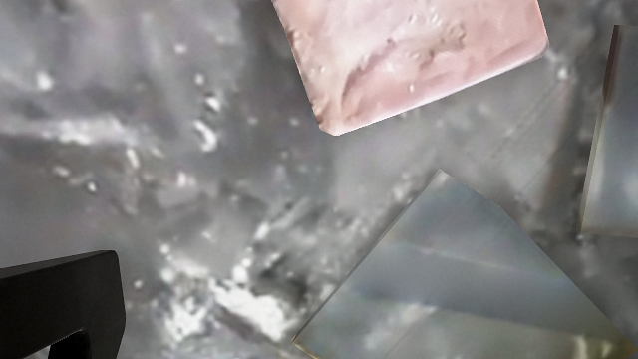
jaw tip to the spot at (626, 150) distance - 11.2cm
fingertips to the spot at (353, 320) - 8.7cm
the spot at (439, 216) offset from fingertips along pointing direction - 7.4cm
the spot at (439, 216) lateral displacement relative to the gripper - Right 2.4cm
